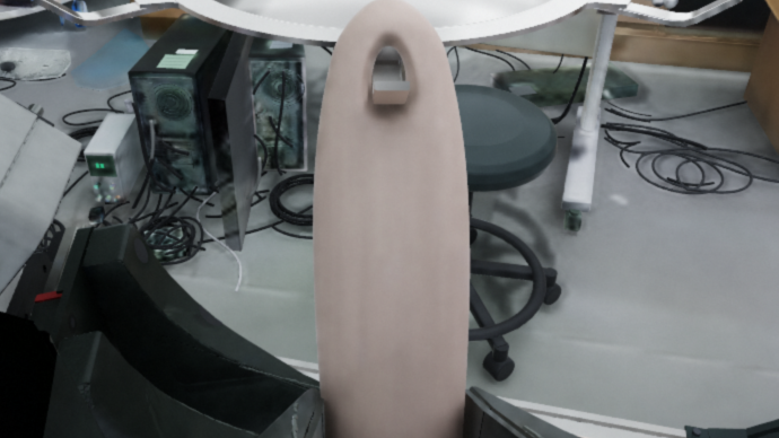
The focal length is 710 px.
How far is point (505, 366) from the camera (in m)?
1.30
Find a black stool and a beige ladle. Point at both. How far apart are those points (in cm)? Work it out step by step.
Black stool: at (501, 126), depth ≈ 123.7 cm
Beige ladle: at (391, 233), depth ≈ 9.9 cm
Gap in the image plane ≈ 27.0 cm
Depth gap = 123.7 − 9.9 = 113.8 cm
Total distance = √(gap in the image plane² + depth gap²) = √(27.0² + 113.8²) = 117.0 cm
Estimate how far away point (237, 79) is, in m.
1.59
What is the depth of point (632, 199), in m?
1.81
